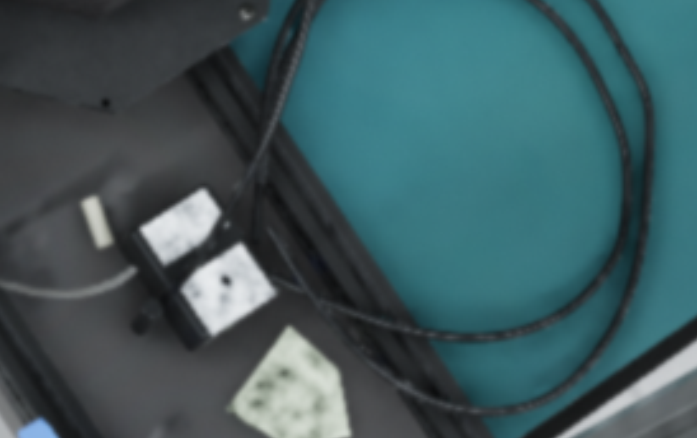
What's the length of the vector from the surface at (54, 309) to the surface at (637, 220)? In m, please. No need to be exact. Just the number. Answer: 0.3
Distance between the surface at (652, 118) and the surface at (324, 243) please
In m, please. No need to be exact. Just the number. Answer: 0.2
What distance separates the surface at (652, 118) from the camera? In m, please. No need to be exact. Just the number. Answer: 1.7
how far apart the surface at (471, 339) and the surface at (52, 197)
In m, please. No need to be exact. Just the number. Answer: 0.2
